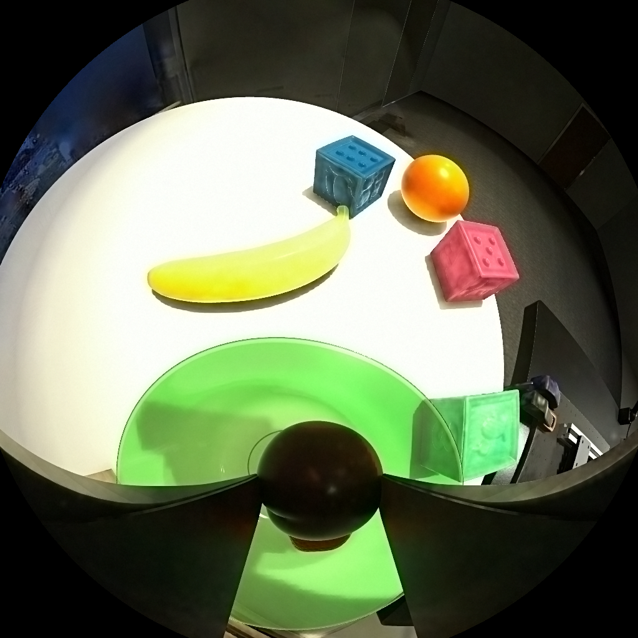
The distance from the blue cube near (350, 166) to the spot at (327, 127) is 19.4cm.
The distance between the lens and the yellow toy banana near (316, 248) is 15.8cm.
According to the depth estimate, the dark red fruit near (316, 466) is 6.6cm from the camera.
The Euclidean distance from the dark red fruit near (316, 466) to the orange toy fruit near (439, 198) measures 21.9cm.
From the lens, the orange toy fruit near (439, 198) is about 17.5cm away.
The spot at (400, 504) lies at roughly 5.1cm from the camera.
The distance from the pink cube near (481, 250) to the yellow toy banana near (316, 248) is 13.5cm.
